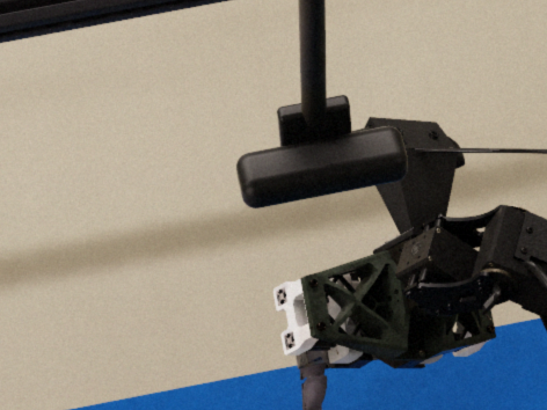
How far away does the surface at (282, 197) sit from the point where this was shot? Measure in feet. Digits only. 6.6
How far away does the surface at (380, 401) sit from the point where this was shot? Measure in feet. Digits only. 9.2
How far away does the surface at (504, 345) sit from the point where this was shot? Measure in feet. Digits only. 9.3
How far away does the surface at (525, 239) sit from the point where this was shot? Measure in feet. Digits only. 7.5
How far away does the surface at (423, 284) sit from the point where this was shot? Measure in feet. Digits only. 7.6
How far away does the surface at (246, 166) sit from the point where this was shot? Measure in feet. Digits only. 6.6
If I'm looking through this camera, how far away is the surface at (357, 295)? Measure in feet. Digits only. 7.7
